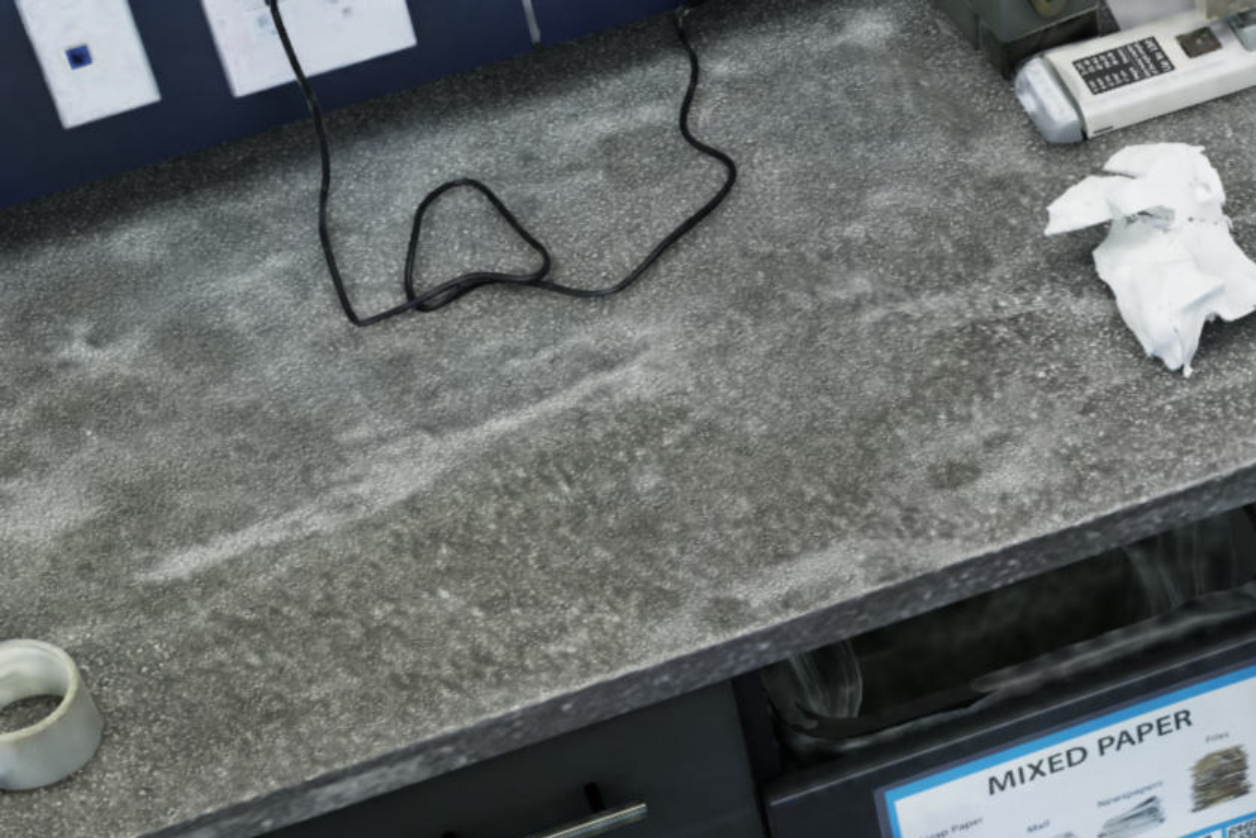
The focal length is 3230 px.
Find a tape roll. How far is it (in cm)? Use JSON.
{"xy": [78, 715], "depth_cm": 194.2}
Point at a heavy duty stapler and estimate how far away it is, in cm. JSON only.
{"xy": [1155, 69], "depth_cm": 228.2}
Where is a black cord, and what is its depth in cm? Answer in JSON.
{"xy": [449, 298], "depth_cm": 221.7}
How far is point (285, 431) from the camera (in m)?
2.151
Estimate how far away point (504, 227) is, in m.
2.273
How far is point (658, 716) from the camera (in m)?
2.027
